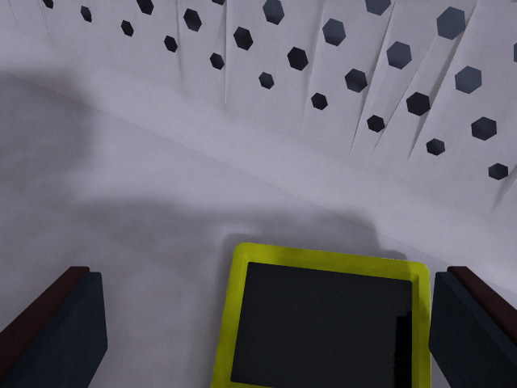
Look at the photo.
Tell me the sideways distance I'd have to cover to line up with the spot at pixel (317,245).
0.015 m right
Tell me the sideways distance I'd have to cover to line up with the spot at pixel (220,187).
0.014 m left
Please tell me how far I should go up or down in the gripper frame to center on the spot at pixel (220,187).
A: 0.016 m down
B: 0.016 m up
B
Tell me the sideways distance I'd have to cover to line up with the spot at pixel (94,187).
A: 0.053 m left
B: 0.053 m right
A
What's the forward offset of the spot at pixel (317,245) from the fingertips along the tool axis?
0.022 m
